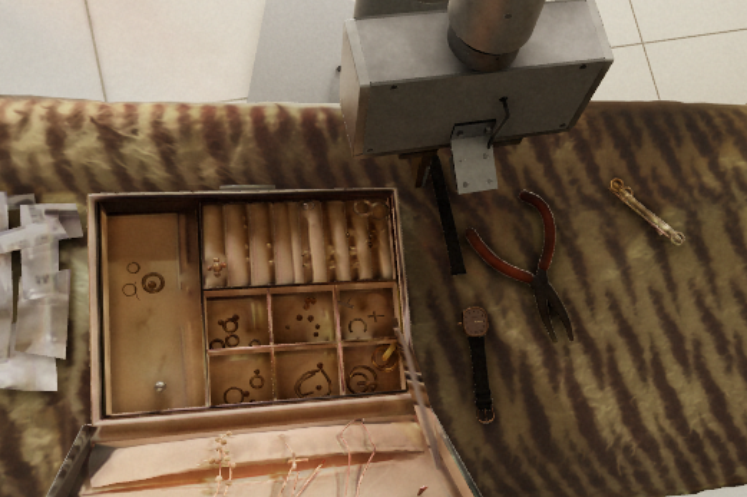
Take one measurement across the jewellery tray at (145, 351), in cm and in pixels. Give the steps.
Actual size ~ 19.6 cm
Edge pixels: (100, 311), (401, 301)
Size in the image = sqrt((401 - 100)**2 + (311 - 301)**2) = 301 px
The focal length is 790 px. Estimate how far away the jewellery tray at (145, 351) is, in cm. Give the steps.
Distance from the camera = focal length * actual size / size in the image = 790 * 19.6 / 301 = 51.4 cm
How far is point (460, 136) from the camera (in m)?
0.495
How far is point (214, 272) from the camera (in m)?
0.515
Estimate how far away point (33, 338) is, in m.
0.520
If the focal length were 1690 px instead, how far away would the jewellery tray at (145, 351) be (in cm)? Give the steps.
Distance from the camera = focal length * actual size / size in the image = 1690 * 19.6 / 301 = 110.0 cm
